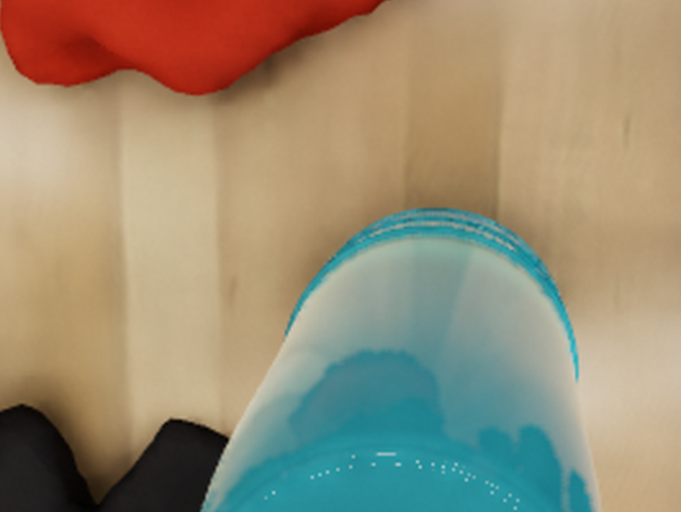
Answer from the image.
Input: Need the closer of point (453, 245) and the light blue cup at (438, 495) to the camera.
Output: the light blue cup at (438, 495)
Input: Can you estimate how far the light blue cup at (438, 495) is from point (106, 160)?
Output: 16.8cm
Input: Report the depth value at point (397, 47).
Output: 21.5cm
